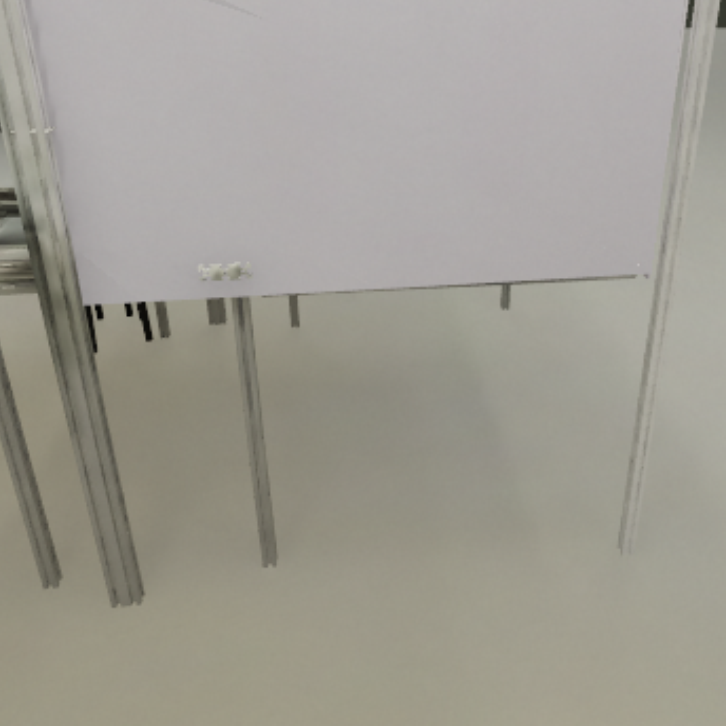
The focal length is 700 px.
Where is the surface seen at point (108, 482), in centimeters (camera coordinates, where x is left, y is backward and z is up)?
(48.2, -146.6, -21.7)

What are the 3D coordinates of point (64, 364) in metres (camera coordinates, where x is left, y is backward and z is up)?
(0.523, -1.325, 0.009)

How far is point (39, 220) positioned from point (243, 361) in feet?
1.441

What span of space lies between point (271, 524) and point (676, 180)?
109.8cm

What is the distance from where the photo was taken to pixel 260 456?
152.5 centimetres

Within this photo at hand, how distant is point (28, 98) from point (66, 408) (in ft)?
1.834

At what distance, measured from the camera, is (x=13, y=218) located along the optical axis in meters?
1.482

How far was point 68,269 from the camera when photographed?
1.218 m

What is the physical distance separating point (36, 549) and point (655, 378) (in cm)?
133.2

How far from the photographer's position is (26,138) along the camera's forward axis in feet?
3.594

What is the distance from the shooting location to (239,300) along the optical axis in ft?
4.419

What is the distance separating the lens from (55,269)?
121.7cm

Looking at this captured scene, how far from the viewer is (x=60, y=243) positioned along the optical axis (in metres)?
1.193

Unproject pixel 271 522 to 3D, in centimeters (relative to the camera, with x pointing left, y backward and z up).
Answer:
(18.9, -161.6, -33.2)

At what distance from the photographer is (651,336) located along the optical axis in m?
1.361

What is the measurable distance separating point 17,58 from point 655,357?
4.010 ft

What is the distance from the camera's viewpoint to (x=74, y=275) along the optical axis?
1250 mm
